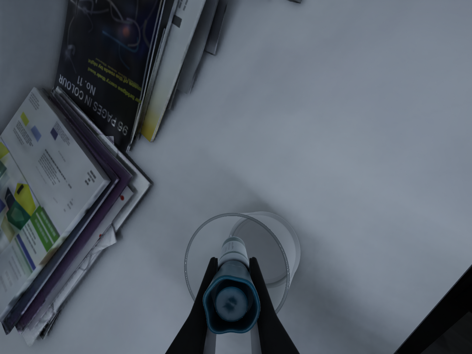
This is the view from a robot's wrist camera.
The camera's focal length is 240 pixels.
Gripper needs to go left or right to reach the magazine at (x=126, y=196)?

left

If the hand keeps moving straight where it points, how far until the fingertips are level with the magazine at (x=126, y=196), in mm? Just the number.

178

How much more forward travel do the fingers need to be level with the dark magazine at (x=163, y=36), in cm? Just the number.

22.3

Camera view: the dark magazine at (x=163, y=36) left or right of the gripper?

left

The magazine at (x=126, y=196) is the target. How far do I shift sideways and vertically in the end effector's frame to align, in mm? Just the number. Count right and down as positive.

-135, 64

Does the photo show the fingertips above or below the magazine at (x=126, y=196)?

below

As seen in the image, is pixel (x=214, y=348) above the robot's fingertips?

no

